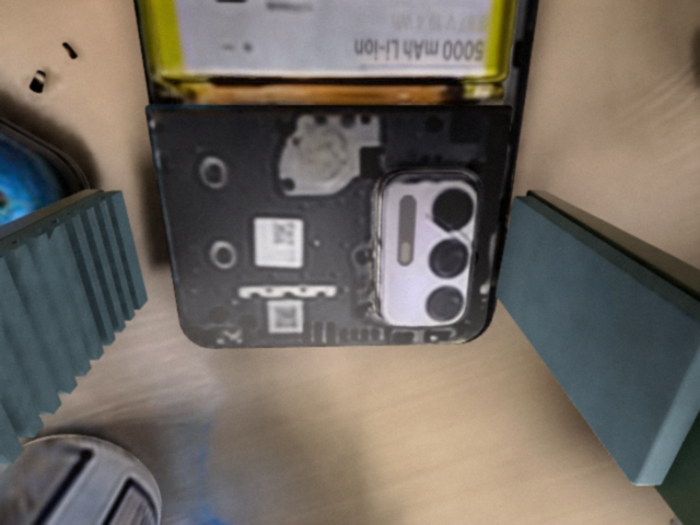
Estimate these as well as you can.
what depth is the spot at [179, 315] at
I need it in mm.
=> I'd estimate 87 mm.
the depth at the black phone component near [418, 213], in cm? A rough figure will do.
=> That's 8 cm.
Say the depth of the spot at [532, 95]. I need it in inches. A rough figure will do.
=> Looks like 3 in.
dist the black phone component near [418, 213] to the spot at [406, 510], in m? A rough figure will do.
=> 0.10 m or so.
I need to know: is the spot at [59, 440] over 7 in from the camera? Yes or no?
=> No.
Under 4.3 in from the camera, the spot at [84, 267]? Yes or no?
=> Yes.
